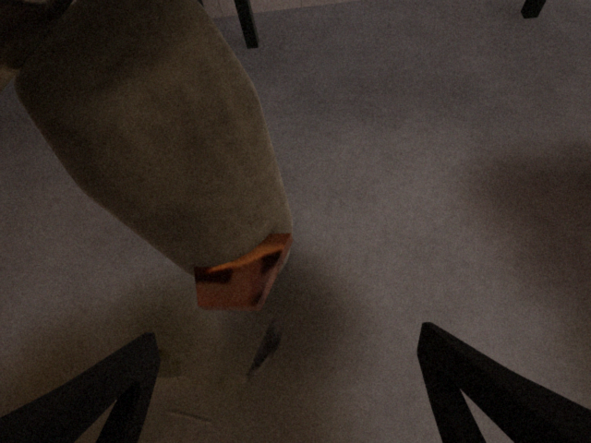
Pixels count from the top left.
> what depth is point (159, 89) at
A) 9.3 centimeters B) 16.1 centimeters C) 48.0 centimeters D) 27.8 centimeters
D
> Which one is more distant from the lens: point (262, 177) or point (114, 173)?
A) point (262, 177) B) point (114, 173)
A
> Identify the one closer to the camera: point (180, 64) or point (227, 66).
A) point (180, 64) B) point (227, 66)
A
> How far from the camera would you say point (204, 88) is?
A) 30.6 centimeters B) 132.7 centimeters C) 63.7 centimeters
A
